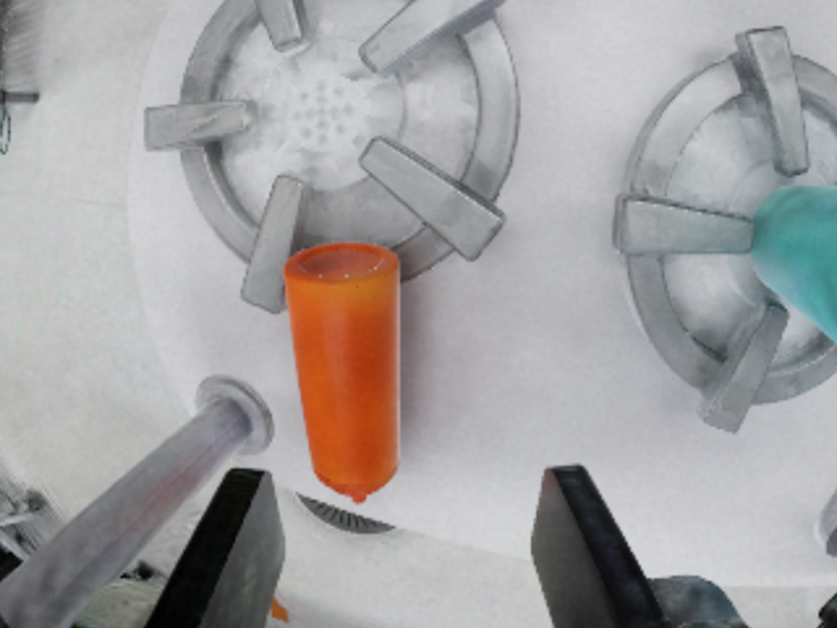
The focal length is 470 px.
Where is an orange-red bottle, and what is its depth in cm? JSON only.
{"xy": [333, 383], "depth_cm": 14.0}
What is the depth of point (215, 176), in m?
0.169
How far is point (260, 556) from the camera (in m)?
0.064
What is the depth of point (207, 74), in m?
0.155
